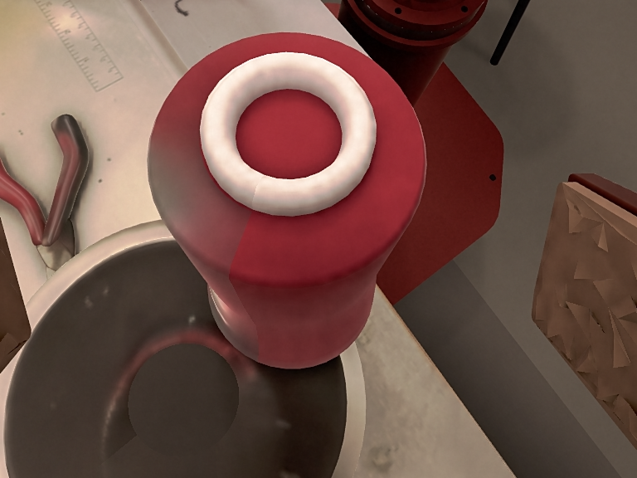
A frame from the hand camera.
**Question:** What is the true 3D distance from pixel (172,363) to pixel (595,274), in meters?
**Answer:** The 3D distance between pixel (172,363) and pixel (595,274) comes to 0.140 meters.

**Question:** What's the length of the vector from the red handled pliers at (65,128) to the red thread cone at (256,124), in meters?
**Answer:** The vector from the red handled pliers at (65,128) to the red thread cone at (256,124) has a length of 0.290 meters.

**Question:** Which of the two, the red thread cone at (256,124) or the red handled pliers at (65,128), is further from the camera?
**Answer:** Of the red thread cone at (256,124) and the red handled pliers at (65,128), the one sitting further away is the red handled pliers.

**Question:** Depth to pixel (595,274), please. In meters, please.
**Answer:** From the look of it, pixel (595,274) is 0.059 meters from the camera.

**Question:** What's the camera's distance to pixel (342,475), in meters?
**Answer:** From the lens, pixel (342,475) is about 0.164 meters away.

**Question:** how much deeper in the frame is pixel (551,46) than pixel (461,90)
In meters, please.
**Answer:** The depth of pixel (551,46) minus the depth of pixel (461,90) comes out to 0.315 meters.

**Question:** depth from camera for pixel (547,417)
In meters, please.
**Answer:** Pixel (547,417) has a depth from the camera of 1.103 meters.

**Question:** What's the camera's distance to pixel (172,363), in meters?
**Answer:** From the look of it, pixel (172,363) is 0.165 meters from the camera.

